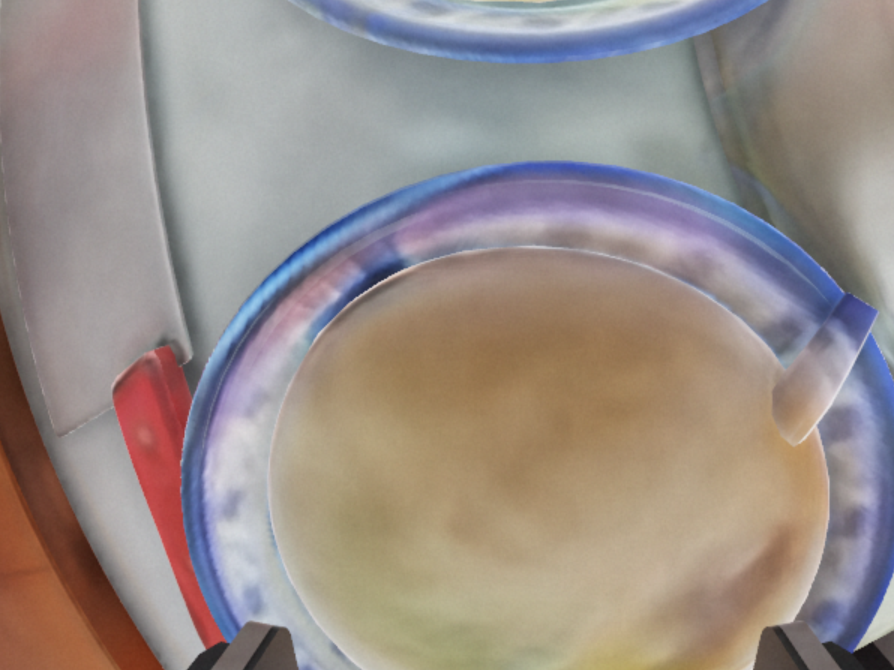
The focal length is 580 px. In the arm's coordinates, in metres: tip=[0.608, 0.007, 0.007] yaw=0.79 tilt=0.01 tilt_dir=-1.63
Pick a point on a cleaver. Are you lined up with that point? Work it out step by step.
Cleaver: at (60, 203)
Spot straight below the gripper: (526, 602)
Gap right in the image ≈ -0.162 m
Gap up in the image ≈ 0.092 m
Image right, in the arm's axes = (cos(yaw), sin(yaw)) = (cos(0.79), sin(0.79)) = (0.704, 0.710)
Image up, in the arm's axes = (-sin(yaw), cos(yaw)) = (-0.710, 0.704)
Move = gap right × image right + gap up × image up = -0.162 × (0.704, 0.710) + 0.092 × (-0.710, 0.704) = (-0.179, -0.050) m
Target = tip + move = (0.608, 0.007) + (-0.179, -0.050) = (0.429, -0.043) m
Distance to move = √((-0.179)² + (-0.050)²) = 0.186 m
Lined up (within 0.02 m)? 0.186 ≥ 0.02, so no
